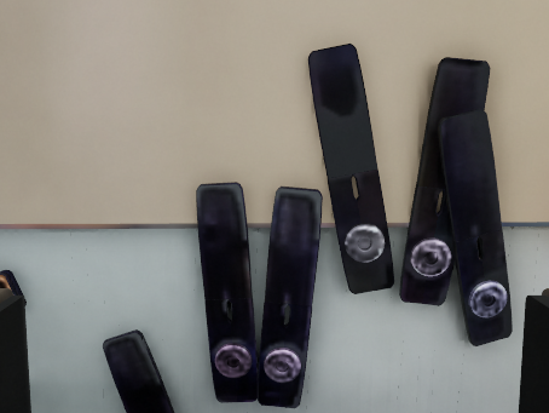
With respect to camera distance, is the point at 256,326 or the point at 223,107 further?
the point at 256,326

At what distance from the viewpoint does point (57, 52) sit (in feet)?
0.650

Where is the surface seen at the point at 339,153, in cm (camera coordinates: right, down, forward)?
(2.4, -2.0, 19.8)

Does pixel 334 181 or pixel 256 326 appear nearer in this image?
pixel 334 181

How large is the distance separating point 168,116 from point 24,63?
0.058m

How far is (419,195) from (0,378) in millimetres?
154

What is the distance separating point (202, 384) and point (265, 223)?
77 millimetres

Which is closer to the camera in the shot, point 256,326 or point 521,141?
point 521,141

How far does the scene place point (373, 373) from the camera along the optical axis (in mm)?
224

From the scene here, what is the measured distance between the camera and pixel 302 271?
209 millimetres

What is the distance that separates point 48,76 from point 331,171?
4.44 inches

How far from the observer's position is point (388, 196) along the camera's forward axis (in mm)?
203

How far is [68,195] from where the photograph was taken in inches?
8.18

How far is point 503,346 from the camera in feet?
0.721

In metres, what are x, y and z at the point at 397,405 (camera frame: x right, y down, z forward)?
(0.051, 0.083, 0.226)

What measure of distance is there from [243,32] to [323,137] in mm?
49

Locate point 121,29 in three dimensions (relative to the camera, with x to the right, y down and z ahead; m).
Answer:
(-0.057, -0.066, 0.196)

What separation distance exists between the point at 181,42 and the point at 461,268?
0.135m

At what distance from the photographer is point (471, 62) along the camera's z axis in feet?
0.612

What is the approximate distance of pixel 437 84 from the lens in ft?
0.619

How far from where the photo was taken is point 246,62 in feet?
0.644
